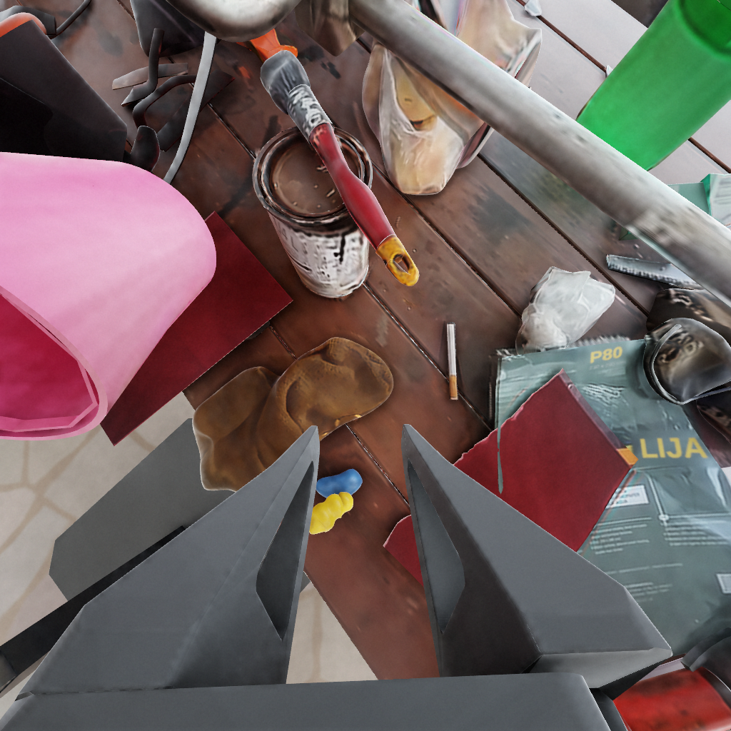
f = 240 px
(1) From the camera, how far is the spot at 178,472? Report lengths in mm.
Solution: 712 mm
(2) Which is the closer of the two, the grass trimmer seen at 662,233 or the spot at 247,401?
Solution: the grass trimmer seen at 662,233
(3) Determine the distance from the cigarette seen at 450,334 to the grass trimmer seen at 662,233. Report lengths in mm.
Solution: 146 mm
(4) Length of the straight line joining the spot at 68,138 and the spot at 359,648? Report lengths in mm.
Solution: 511 mm
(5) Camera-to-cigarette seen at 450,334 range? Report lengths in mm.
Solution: 244 mm
